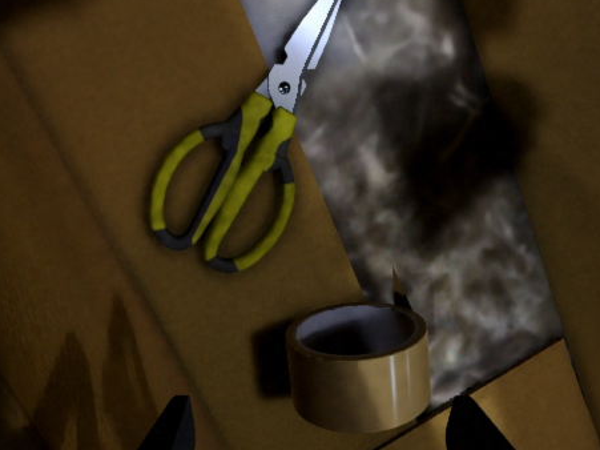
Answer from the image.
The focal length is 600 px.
the tan packing tape roll @ x=382, y=388 depth estimate: 34.7cm
distance from camera to the spot at x=192, y=109: 37.3cm
camera depth of the spot at x=516, y=426: 49.1cm
